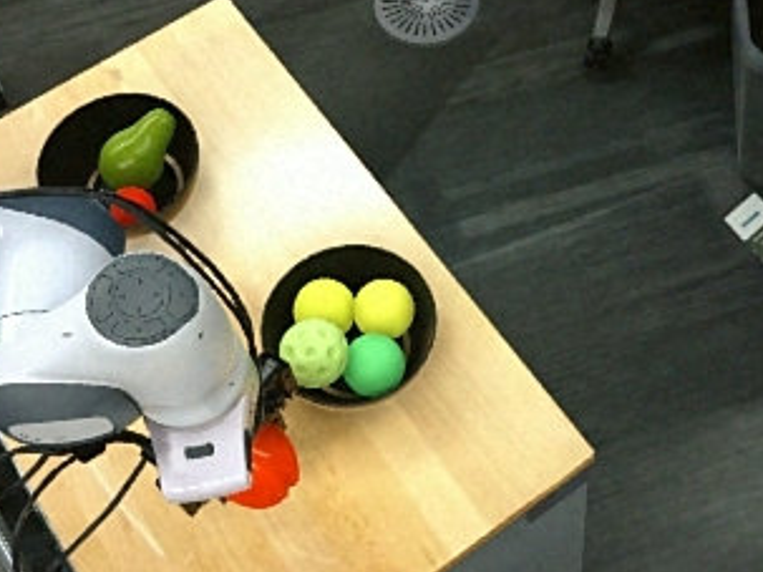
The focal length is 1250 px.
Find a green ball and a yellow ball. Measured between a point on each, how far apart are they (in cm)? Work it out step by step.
Green ball: at (376, 364), depth ≈ 118.1 cm
Yellow ball: at (381, 311), depth ≈ 120.7 cm
Difference across the image ≈ 4.7 cm
Depth difference = 120.7 - 118.1 = 2.6 cm
Straight-line distance = √(difference across the image² + depth difference²) = √(4.7² + 2.6²) = 5.4 cm
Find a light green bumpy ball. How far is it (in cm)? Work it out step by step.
Location: (305, 338)
Edges: (297, 323), (333, 380)
Size in pixels = √((333 - 297)² + (380 - 323)²) = 67 px
Physical size ≈ 6.4 cm
Depth = focal length · physical size / size in pixels = 1250 · 6.4 / 67 = 119.4 cm
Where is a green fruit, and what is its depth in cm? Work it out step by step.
Location: (122, 162)
Edges: (108, 183), (173, 118)
Size in pixels = √((173 - 108)² + (183 - 118)²) = 92 px
Physical size ≈ 9.6 cm
Depth = focal length · physical size / size in pixels = 1250 · 9.6 / 92 = 130.4 cm
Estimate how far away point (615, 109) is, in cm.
244.1
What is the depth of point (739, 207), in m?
2.31
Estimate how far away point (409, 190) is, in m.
2.37
